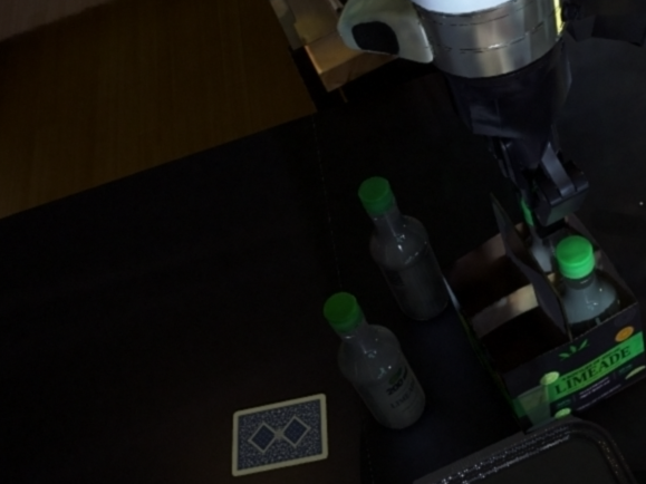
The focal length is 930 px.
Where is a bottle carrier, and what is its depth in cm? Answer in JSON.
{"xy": [508, 336], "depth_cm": 80.7}
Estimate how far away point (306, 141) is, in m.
1.012
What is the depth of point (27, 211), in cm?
107.9
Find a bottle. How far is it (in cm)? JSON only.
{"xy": [402, 249], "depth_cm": 75.8}
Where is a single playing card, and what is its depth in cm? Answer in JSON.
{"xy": [270, 425], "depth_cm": 82.6}
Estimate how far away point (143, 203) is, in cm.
103.1
